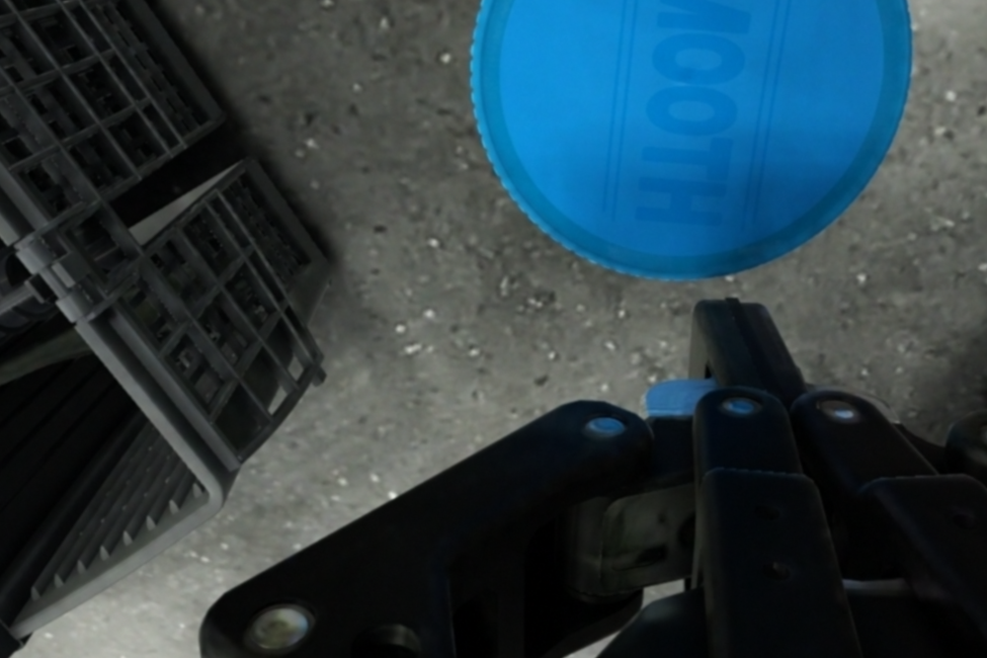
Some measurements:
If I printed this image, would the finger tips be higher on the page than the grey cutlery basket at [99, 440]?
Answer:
Yes.
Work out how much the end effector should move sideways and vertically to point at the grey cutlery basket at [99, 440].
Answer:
0.163 m to the left, 0.072 m down.
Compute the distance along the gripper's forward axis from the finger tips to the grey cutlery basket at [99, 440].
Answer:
About 0.086 m.
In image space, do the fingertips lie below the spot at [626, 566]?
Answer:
No.
